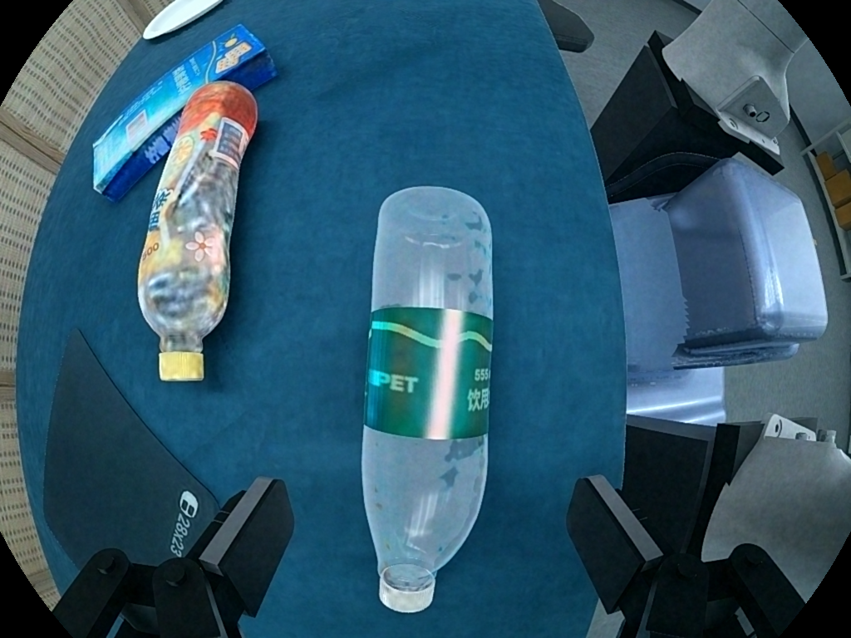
So which is further, the blue box at (125,159) or the drink bottle at (190,208)?
a: the blue box b: the drink bottle
a
Would you mind estimating how wide the clear water bottle at (446,275) is?
a: 5.7 centimeters b: 3.3 centimeters
a
Please tell me the depth of the clear water bottle at (446,275) as seen from the camera.
a: 14.1 centimeters b: 3.5 centimeters c: 28.1 centimeters d: 7.0 centimeters
a
